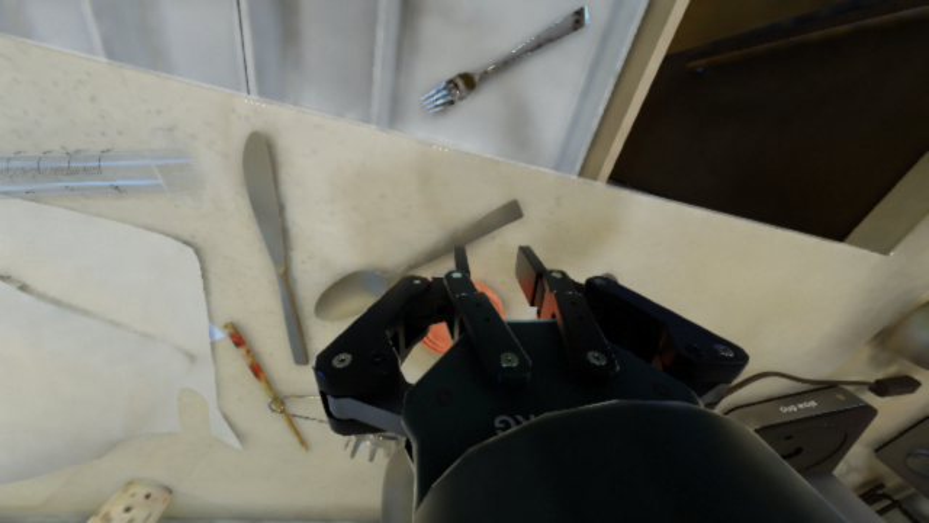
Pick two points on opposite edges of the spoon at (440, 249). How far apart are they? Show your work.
Actual size ≈ 20.4 cm
Endpoints: (313, 313), (520, 210)
Size in pixels = sqrt((520 - 313)^2 + (313 - 210)^2) = 231 px
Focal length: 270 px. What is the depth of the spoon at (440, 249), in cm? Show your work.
Distance from the camera = focal length * actual size / size in pixels = 270 * 20.4 / 231 = 23.8 cm
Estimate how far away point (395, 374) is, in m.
0.078
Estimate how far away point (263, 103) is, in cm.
18.1
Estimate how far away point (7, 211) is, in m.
0.200
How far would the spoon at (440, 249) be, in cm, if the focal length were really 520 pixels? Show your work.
Distance from the camera = focal length * actual size / size in pixels = 520 * 20.4 / 231 = 45.9 cm
